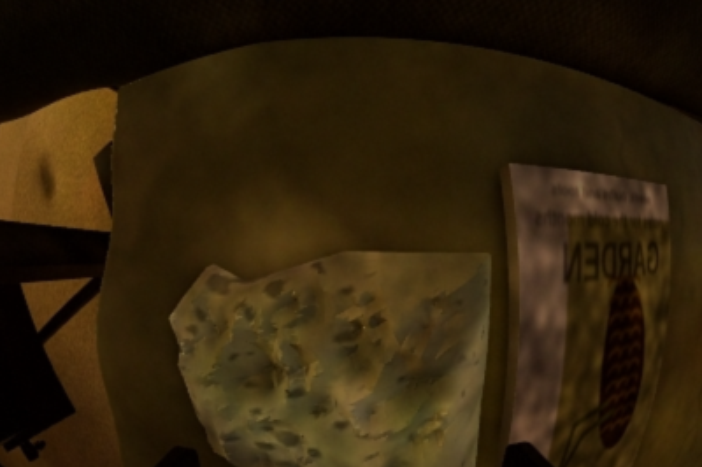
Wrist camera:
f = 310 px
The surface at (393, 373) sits 3 centimeters from the gripper's fingertips.
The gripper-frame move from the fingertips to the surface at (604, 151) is 13 centimeters right, 12 centimeters up and 4 centimeters forward.
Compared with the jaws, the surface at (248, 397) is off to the left.
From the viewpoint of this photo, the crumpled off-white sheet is 9 centimeters away.
